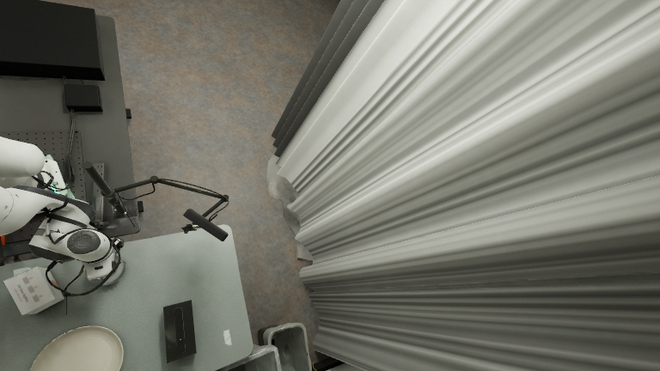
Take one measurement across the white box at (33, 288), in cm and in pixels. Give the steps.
Real size ≈ 14.6 cm
Endpoints: (24, 272), (44, 308)
Apparent size = sqrt((44 - 24)^2 + (308 - 272)^2) = 41 px
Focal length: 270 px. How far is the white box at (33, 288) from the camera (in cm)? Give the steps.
Depth = focal length * real size / apparent size = 270 * 14.6 / 41 = 96.1 cm
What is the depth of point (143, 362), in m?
1.028
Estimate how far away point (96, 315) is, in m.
1.016
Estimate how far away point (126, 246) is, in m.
1.131
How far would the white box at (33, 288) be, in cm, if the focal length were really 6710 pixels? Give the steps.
Depth = focal length * real size / apparent size = 6710 * 14.6 / 41 = 2389.4 cm
